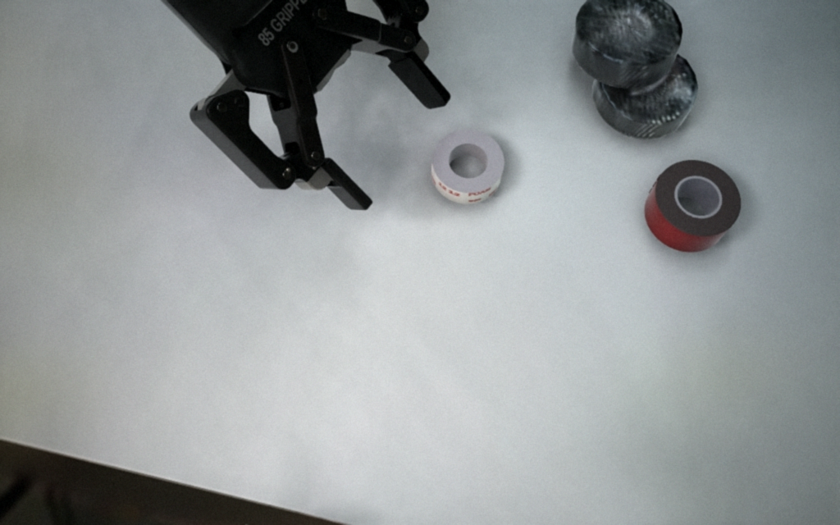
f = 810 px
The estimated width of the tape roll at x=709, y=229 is fifty-eight millimetres.
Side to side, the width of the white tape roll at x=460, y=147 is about forty-six millimetres.
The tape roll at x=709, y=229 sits four hundred ninety-two millimetres from the camera.
